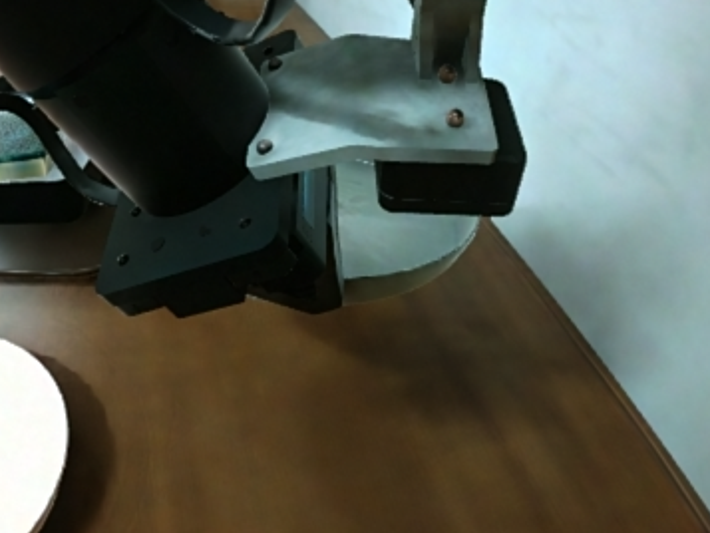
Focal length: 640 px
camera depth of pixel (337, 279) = 10 inches
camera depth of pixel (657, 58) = 13 inches
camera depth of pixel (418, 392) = 14 inches
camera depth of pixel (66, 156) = 9 inches
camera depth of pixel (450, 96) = 7 inches
